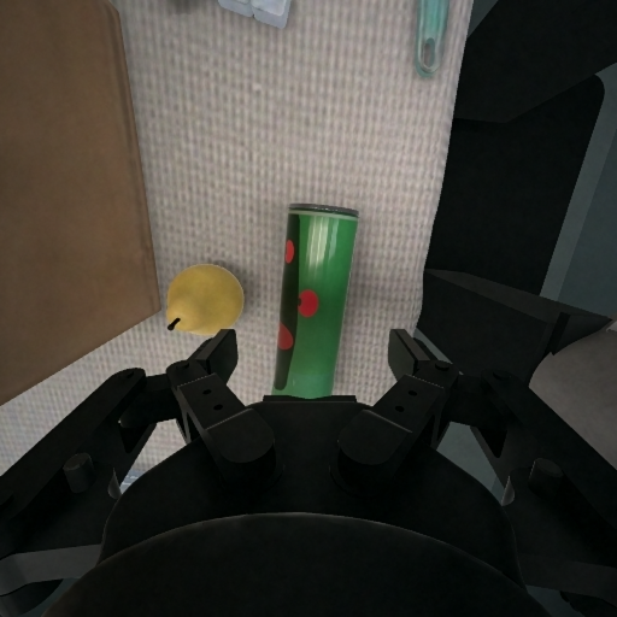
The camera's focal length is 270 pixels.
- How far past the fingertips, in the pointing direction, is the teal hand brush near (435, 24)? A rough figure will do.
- 15 cm.
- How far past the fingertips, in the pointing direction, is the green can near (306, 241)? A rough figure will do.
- 9 cm.
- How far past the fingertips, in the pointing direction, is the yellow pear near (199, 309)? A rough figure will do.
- 7 cm.
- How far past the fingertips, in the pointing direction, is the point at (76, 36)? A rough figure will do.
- 11 cm.
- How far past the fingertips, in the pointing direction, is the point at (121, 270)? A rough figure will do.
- 11 cm.
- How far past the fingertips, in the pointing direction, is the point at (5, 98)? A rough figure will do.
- 4 cm.
